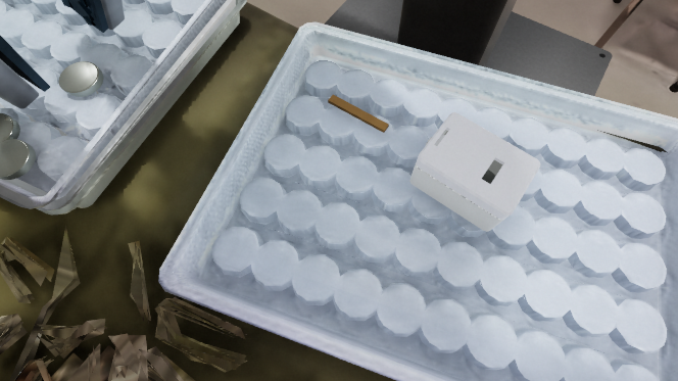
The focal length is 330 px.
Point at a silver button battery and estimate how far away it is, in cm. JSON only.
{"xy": [86, 82], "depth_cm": 9.5}
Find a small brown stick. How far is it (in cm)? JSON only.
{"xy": [380, 126], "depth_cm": 10.0}
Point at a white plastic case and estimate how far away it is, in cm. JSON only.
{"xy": [468, 150], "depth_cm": 8.3}
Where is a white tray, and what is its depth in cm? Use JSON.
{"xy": [604, 339], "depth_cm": 8.4}
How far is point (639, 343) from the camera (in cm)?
8.0
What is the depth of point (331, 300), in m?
0.086
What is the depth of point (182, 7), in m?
0.109
